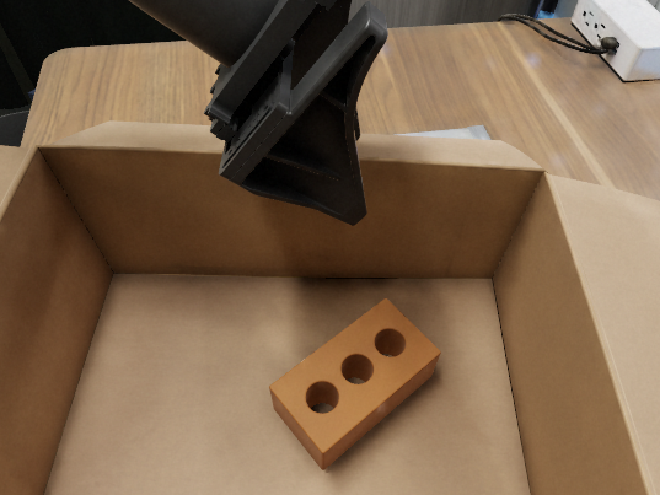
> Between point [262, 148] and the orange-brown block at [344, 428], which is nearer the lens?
Point [262, 148].
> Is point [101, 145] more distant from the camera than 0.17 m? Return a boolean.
True
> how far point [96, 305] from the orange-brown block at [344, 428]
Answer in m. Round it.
0.21 m.
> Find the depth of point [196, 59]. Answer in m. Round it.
0.65 m.
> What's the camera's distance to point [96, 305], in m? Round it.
0.40 m.
